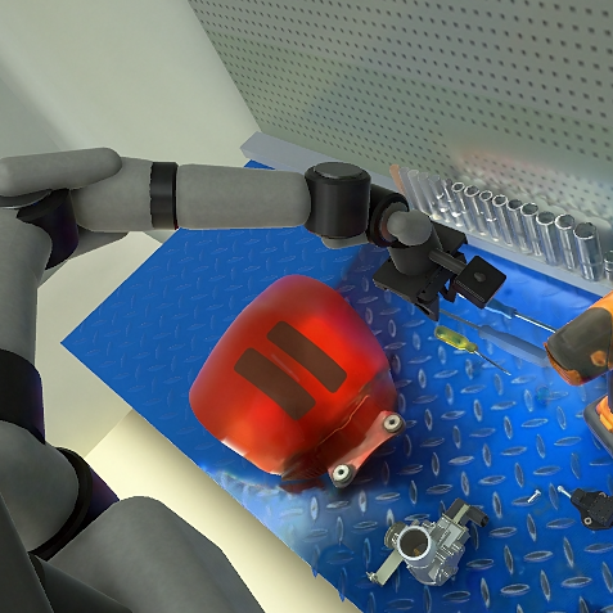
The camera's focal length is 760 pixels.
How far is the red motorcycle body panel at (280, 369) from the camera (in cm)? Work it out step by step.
Physical size ≈ 23.0 cm
Edges: (232, 321), (370, 458)
Size in the image = √((370 - 232)² + (458 - 321)²) = 194 px
Distance from the camera = focal length × physical size / size in the image = 760 × 23.0 / 194 = 90.1 cm
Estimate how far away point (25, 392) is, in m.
0.51
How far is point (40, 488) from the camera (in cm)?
49.5
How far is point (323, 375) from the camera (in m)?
0.84
